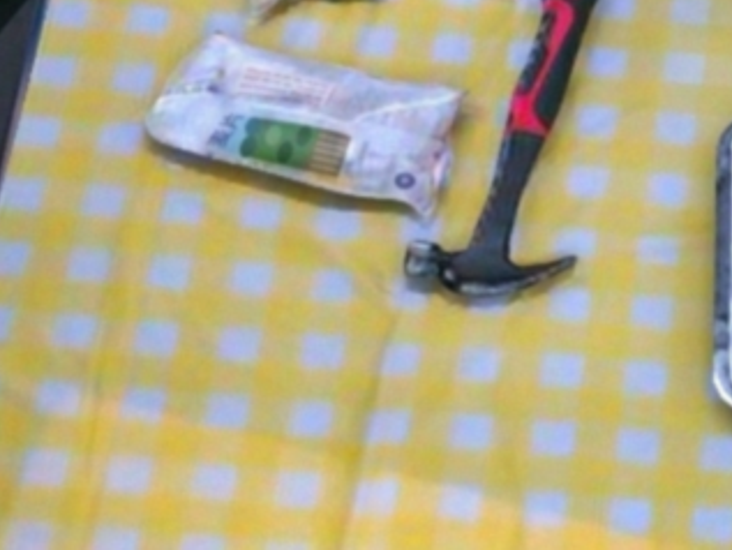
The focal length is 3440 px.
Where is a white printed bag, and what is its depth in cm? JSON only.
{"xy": [359, 116], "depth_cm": 238.8}
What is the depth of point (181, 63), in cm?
244.9
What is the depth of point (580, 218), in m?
2.36
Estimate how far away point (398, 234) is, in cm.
236.3
